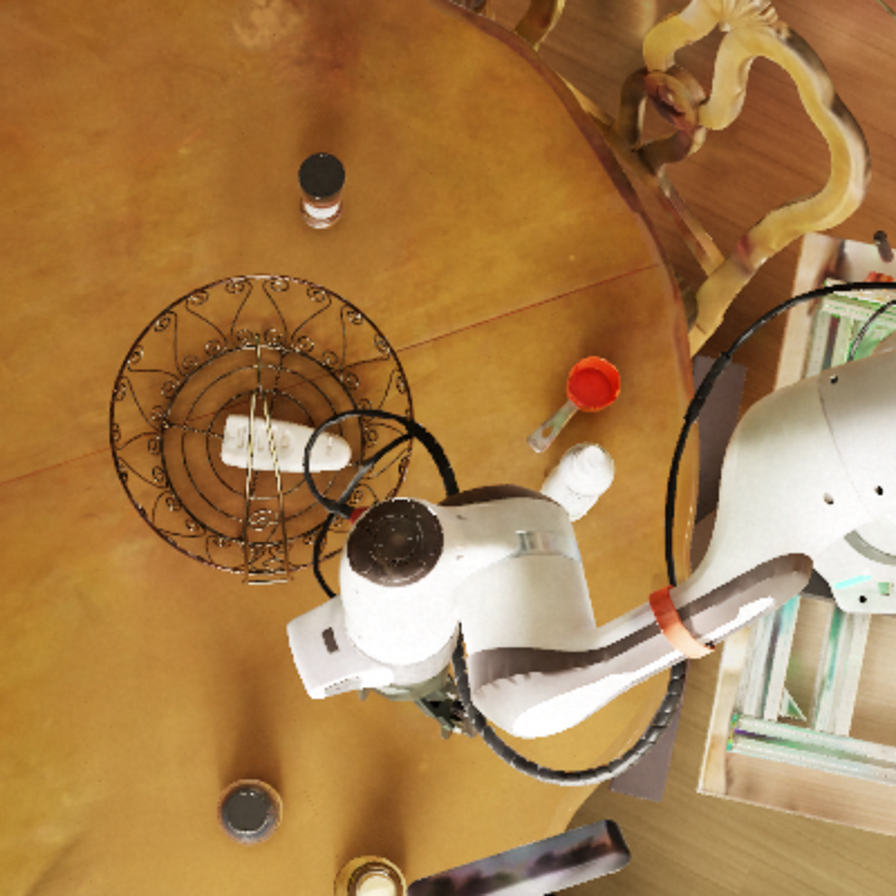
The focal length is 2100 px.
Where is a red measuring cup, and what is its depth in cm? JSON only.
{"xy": [585, 388], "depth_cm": 220.2}
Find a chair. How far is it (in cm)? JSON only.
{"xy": [722, 283], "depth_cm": 247.1}
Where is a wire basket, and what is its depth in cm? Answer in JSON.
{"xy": [276, 346], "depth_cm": 219.3}
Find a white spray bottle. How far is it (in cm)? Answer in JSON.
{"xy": [572, 478], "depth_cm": 201.1}
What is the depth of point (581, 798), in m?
2.13
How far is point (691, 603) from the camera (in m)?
1.46
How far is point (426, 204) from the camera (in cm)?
223.9
